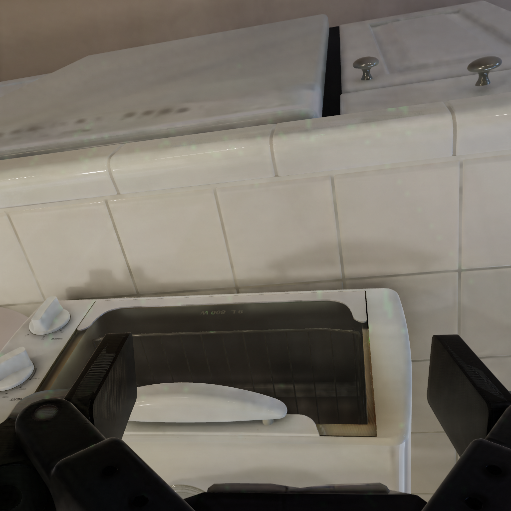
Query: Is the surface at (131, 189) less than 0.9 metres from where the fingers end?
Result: Yes
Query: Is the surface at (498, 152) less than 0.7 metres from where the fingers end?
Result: Yes
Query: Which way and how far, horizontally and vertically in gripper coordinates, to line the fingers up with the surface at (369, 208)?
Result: Right 0.099 metres; down 0.026 metres
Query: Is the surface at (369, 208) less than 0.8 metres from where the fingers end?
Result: Yes
